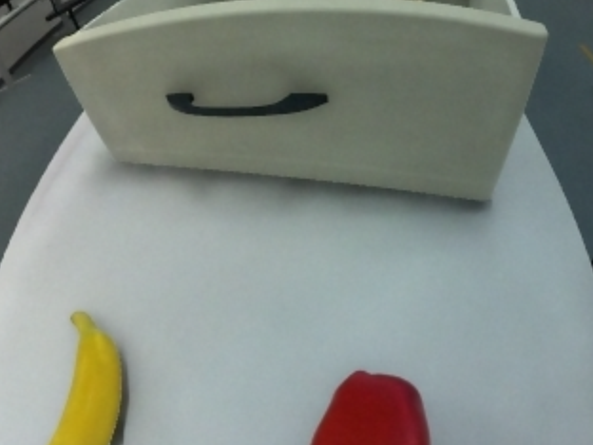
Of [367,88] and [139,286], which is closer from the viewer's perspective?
[367,88]

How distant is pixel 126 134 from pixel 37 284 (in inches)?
6.85

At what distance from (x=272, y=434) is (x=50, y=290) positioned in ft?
0.847

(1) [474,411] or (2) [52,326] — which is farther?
(2) [52,326]

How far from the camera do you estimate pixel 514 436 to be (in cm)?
16.9

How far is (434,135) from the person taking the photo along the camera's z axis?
0.241 meters

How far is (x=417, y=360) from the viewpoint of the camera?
0.214m

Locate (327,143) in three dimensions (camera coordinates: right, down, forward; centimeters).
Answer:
(2.3, -6.0, 27.8)

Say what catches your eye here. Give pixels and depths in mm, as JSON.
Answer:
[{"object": "white drawer cabinet", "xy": [257, 38], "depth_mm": 221}, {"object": "yellow banana", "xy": [95, 394], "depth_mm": 201}, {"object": "red bell pepper", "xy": [377, 415], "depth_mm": 149}]

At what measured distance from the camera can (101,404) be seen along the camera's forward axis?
0.200 meters

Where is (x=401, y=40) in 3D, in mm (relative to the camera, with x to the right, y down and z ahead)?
(56, -108, 193)

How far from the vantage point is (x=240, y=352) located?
0.238 metres

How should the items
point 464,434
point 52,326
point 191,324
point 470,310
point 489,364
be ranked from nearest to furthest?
1. point 464,434
2. point 489,364
3. point 470,310
4. point 191,324
5. point 52,326

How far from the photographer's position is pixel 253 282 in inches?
10.63

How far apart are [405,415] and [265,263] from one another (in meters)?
0.160

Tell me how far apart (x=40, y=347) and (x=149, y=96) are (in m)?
0.237

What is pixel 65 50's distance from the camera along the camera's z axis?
10.62 inches

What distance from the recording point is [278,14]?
0.662 feet
